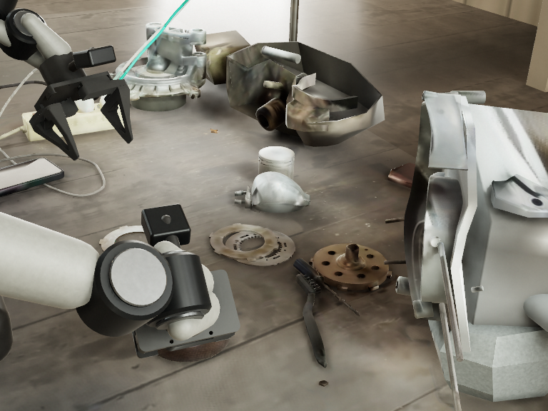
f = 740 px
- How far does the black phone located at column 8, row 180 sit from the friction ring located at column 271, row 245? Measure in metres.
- My estimate is 0.44 m.
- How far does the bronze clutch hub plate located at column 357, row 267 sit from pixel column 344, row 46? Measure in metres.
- My estimate is 1.15 m.
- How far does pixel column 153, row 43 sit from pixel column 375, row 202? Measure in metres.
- My estimate is 0.60 m.
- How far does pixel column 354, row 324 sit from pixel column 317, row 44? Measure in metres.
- My estimate is 1.26 m.
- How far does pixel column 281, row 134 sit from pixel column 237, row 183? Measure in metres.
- My estimate is 0.23 m.
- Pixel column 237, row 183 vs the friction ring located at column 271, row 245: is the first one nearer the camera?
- No.
